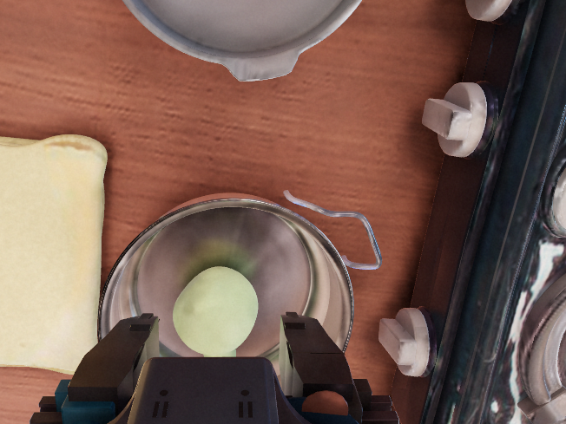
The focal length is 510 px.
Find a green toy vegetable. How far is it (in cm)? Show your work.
Position in the image: (213, 329)
Edge pixels: (192, 349), (239, 273)
Apparent size = √((239 − 192)² + (349 − 273)²) = 89 px
Real size ≈ 3.5 cm
Distance from the camera = focal length × real size ÷ apparent size = 510 × 3.5 ÷ 89 = 20.1 cm
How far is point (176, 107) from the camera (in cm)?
20.3
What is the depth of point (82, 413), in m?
0.13
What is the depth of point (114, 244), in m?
0.22
